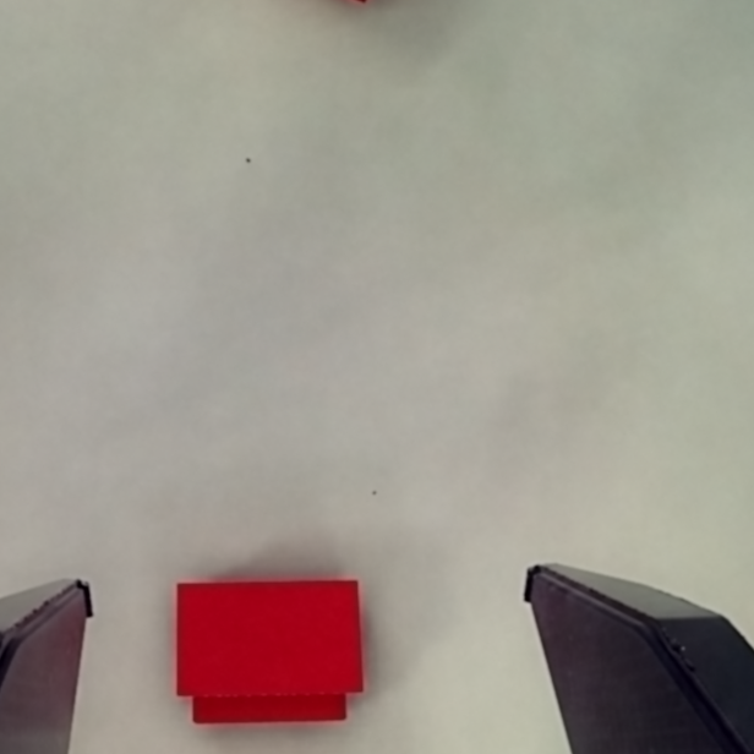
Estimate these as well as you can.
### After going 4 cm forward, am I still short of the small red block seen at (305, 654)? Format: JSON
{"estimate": false}

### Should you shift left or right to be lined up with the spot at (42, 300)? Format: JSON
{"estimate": "left"}

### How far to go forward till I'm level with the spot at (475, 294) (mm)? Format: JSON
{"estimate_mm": 83}

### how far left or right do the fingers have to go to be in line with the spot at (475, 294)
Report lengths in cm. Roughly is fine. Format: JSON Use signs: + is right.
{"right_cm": 4}

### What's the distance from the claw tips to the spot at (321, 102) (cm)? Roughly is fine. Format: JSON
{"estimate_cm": 13}

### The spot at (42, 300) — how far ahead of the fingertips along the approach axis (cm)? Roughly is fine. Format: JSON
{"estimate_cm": 8}

